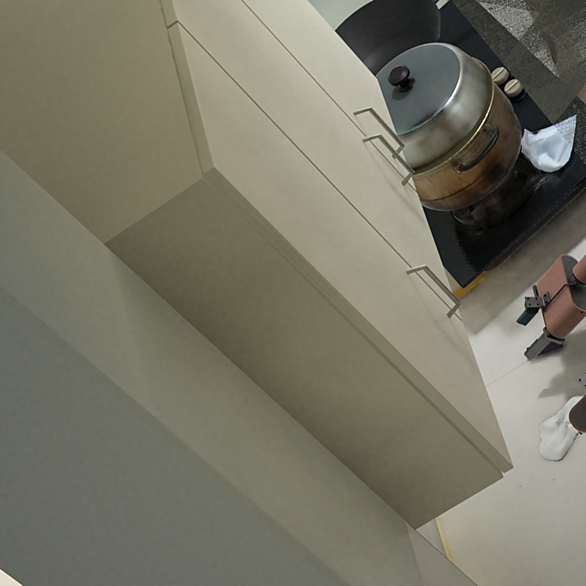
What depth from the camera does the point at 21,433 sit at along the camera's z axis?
2.550 m

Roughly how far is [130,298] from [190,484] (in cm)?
25.2

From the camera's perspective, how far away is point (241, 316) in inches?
114.87

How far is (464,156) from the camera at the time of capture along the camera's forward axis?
4.356 metres

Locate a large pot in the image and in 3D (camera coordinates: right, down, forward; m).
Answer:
(468, 168), at (0.334, -0.237, 4.311)

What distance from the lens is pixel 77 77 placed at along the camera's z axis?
3.041 metres

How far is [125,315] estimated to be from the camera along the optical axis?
2.710 meters

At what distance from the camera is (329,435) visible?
3.096 m

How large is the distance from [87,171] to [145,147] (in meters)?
0.093

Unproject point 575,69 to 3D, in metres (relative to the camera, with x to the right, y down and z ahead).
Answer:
(0.291, -0.230, 2.332)

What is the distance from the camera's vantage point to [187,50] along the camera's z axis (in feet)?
9.633

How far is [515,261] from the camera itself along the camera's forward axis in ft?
15.013

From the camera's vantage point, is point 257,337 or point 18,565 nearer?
point 18,565

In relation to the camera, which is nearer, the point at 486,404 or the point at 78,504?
the point at 78,504

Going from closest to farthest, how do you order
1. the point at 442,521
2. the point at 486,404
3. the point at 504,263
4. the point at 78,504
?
the point at 78,504
the point at 486,404
the point at 442,521
the point at 504,263

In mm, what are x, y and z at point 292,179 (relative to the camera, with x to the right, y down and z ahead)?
(0, -153, 3039)

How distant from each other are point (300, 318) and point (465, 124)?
1486 mm

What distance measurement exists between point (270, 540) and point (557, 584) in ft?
4.632
